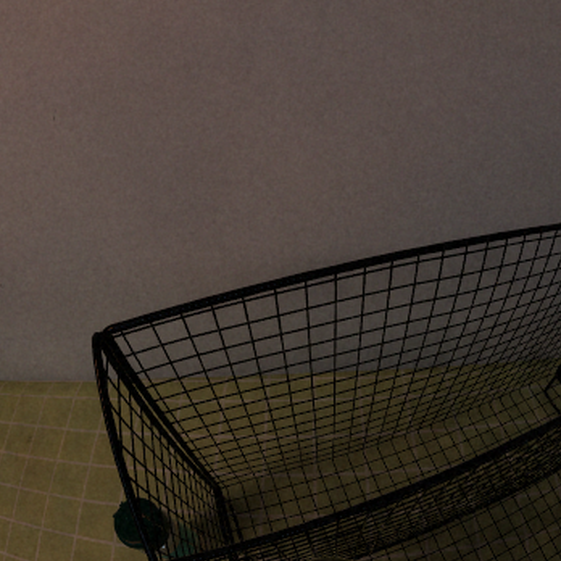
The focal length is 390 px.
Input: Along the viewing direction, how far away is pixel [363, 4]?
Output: 17.3 cm
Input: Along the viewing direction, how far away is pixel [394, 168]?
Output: 24.2 cm
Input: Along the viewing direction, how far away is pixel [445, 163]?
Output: 23.5 cm
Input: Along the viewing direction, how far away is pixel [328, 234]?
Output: 28.2 cm
